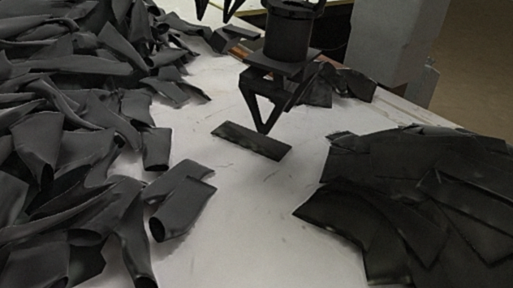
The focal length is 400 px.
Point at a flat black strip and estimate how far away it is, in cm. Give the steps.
Position in the image: (242, 134)
Edges: (217, 126), (285, 154)
Span in pixels = √((285 - 217)² + (154 - 126)²) = 74 px
Physical span ≈ 11.5 cm
Distance from the camera = focal length × physical span / span in pixels = 400 × 11.5 / 74 = 62.2 cm
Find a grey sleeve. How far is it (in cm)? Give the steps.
Position in the image: (195, 200)
Edges: (166, 198), (195, 222)
Span in pixels = √((195 - 166)² + (222 - 198)²) = 38 px
Physical span ≈ 4.1 cm
Distance from the camera = focal length × physical span / span in pixels = 400 × 4.1 / 38 = 43.2 cm
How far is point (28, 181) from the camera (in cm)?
41.6
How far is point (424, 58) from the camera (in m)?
1.073
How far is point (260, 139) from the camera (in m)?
0.594
